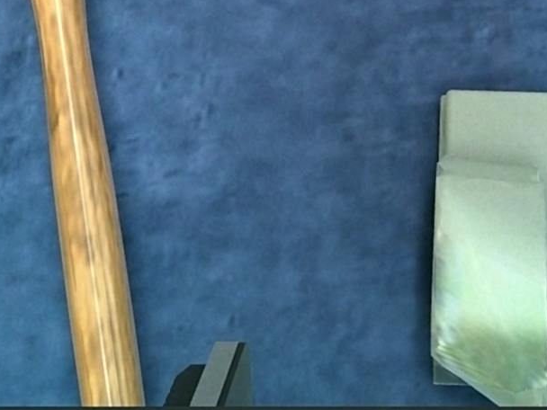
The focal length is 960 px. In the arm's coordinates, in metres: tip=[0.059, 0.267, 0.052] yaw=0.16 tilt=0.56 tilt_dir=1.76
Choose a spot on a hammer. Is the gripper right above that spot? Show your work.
Hammer: pixel (103, 317)
Spot straight below the gripper: (434, 385)
Offset right in the image ≈ -0.112 m
Offset up in the image ≈ 0.021 m
Image right, in the arm's axes = (cos(yaw), sin(yaw)) = (cos(0.16), sin(0.16)) = (0.987, 0.159)
Image up, in the arm's axes = (-sin(yaw), cos(yaw)) = (-0.159, 0.987)
Move = offset right * image right + offset up * image up = -0.112 * (0.987, 0.159) + 0.021 * (-0.159, 0.987) = (-0.114, 0.003) m
New position = tip + move = (0.059, 0.267) + (-0.114, 0.003) = (-0.055, 0.270) m
Distance to move = sqrt((-0.114)^2 + 0.003^2) = 0.114 m
Lined up (within 0.02 m)? 0.114 >= 0.02, so no
